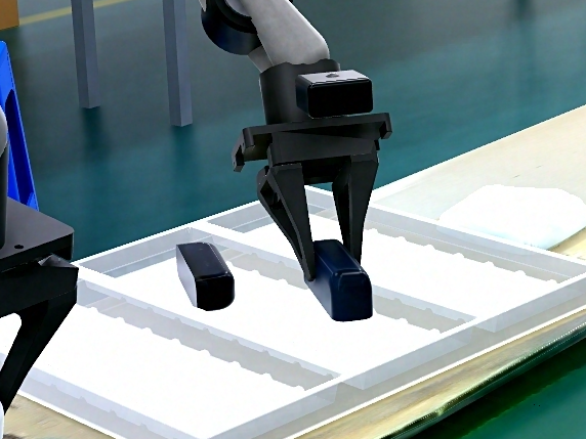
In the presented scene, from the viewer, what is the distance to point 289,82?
119.5 centimetres

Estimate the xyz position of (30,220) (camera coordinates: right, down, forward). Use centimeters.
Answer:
(-11.5, 0.0, 78.9)

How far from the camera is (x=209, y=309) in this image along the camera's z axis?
1.247m

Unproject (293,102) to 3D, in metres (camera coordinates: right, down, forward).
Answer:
(0.000, -0.079, 1.191)

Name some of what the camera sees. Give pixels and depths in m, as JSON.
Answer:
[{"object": "dark navy case", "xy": [346, 283], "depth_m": 1.141}]

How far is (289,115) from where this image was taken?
119.1cm

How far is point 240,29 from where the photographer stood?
3.937 ft

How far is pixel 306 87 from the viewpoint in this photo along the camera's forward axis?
3.644 ft

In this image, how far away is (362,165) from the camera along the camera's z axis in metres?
1.180

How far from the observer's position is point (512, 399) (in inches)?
45.32

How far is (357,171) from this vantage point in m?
1.180
